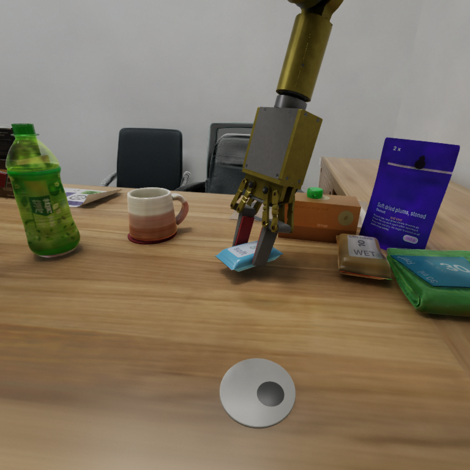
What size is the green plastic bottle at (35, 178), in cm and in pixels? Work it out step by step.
Physical size ≈ 19.3 cm
Opposite edges: (20, 123), (58, 255)
Apparent size = sqrt((58 - 20)^2 + (255 - 123)^2) = 137 px
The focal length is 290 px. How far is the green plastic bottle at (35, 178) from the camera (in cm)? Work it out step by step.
Distance from the camera = focal length * physical size / apparent size = 290 * 19.3 / 137 = 40.9 cm
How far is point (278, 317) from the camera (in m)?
0.35
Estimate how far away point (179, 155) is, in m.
1.61
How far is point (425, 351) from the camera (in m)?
0.31
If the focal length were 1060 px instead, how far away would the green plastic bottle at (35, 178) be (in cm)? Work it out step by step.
Distance from the camera = focal length * physical size / apparent size = 1060 * 19.3 / 137 = 149.3 cm
